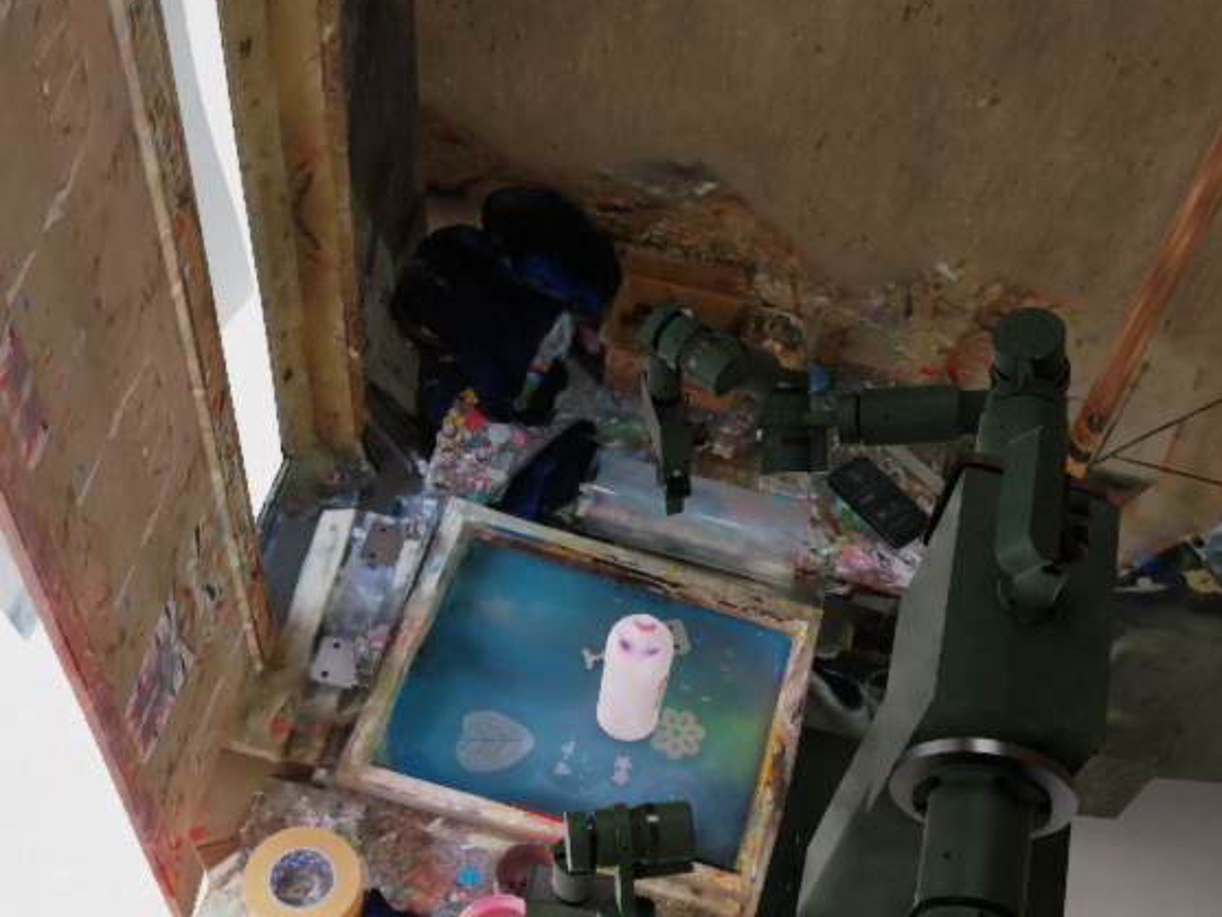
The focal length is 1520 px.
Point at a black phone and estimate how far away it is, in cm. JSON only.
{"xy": [874, 492], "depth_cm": 230.8}
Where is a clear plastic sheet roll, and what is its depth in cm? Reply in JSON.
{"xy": [738, 536], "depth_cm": 215.2}
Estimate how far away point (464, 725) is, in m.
2.01
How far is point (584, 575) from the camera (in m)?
2.16
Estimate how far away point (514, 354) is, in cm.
227.6
